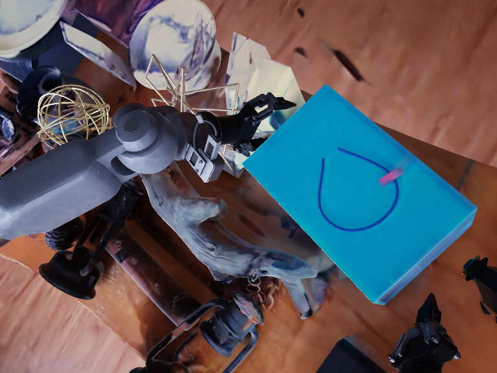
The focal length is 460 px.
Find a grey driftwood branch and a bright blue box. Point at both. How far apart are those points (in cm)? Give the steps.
Grey driftwood branch: pixel (212, 241), depth ≈ 92.6 cm
Bright blue box: pixel (377, 260), depth ≈ 73.3 cm
Difference across the image ≈ 27.8 cm
Depth difference = 92.6 - 73.3 = 19.3 cm
Total distance = sqrt(difference across the image^2 + depth difference^2) = sqrt(27.8^2 + 19.3^2) = 33.8 cm
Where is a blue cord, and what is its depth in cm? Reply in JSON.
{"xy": [386, 180], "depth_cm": 75.1}
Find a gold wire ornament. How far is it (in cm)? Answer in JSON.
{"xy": [103, 126], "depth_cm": 99.5}
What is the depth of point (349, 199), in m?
0.771
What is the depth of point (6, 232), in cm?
66.6
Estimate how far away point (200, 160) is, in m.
0.690
